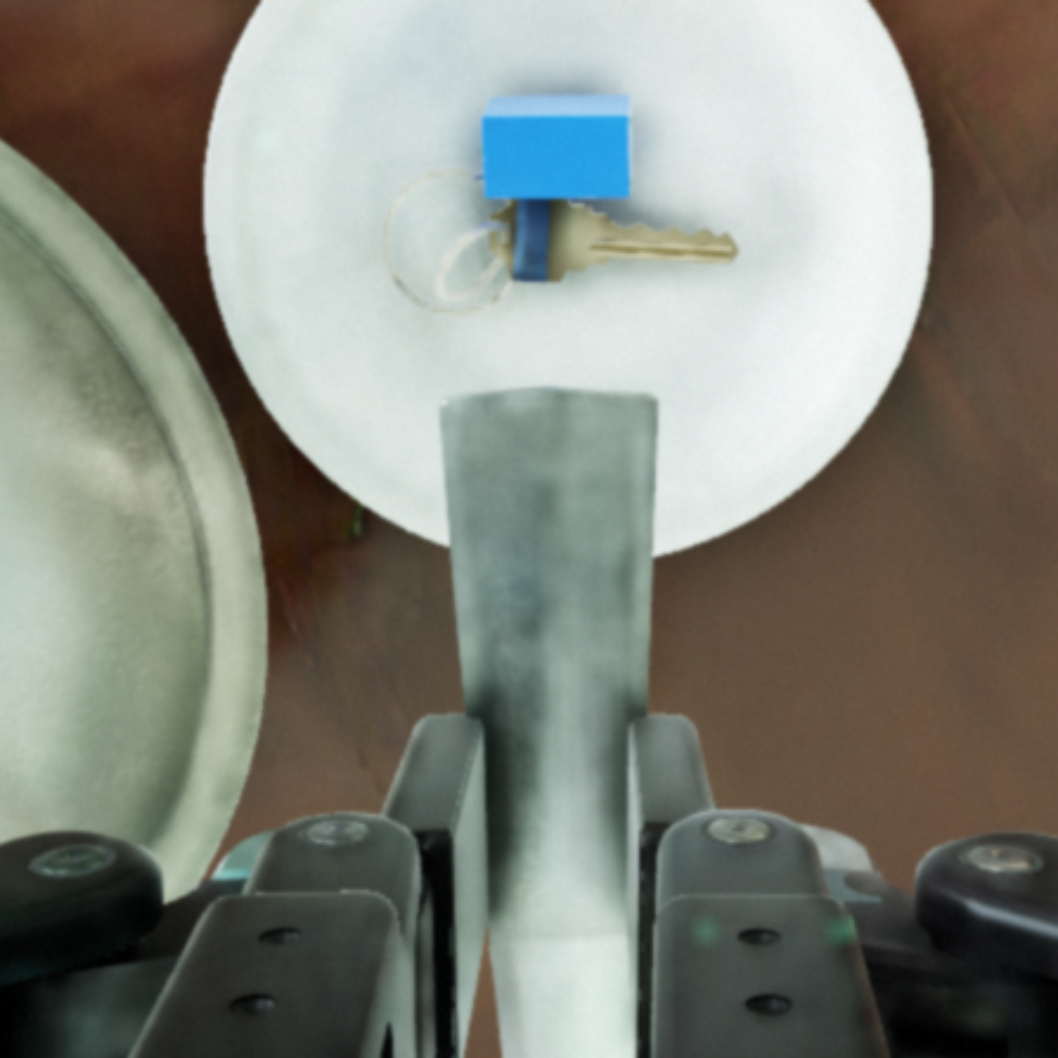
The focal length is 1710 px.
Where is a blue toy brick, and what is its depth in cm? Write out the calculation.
Position in the image: (583, 166)
Opposite edges: (482, 146), (631, 146)
Size in pixels = 631 - 482 = 149 px
Physical size ~ 2.8 cm
Distance from the camera = focal length * physical size / size in pixels = 1710 * 2.8 / 149 = 32.1 cm
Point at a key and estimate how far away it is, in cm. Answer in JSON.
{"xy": [533, 233], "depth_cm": 34.5}
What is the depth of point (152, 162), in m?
0.353
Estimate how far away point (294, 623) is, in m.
0.376
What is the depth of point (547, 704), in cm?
16.7
